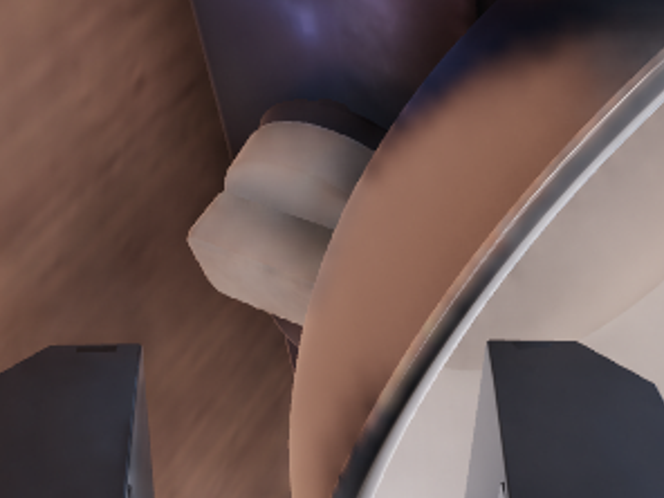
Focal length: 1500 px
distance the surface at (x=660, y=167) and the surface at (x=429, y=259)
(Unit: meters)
0.059m
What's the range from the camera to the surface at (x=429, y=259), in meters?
0.094m
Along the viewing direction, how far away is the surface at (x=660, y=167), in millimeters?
146mm
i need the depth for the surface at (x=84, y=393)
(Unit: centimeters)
9.9cm
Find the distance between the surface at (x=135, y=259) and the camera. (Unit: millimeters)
163mm
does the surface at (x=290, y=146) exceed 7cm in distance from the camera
yep
